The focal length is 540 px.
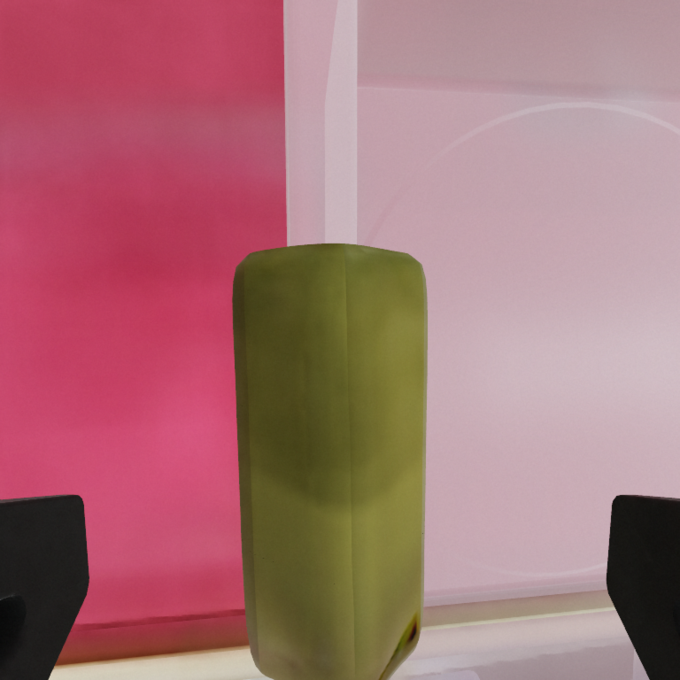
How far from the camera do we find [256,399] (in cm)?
11.2

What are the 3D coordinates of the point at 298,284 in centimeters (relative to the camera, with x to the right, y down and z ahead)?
(-0.8, -1.0, 10.2)

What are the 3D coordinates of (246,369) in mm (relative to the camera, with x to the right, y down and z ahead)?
(-20, 6, 113)

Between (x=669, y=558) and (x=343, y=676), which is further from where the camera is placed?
(x=343, y=676)

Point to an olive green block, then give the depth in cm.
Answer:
[347,544], 10.5 cm

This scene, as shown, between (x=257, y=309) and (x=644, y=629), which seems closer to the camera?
(x=644, y=629)

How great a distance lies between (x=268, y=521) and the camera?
0.374ft

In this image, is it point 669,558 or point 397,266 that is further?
point 397,266

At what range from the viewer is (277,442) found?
110mm

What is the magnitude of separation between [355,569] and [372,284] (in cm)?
5.6

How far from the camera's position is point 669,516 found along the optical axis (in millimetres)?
61

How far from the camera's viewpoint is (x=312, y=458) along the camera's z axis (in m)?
0.105

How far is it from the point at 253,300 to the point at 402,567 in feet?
0.218

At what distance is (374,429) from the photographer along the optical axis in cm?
10.5

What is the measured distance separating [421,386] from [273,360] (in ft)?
0.109

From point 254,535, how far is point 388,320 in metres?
0.055

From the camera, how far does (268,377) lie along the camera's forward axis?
0.109m

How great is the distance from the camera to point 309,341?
10.2cm
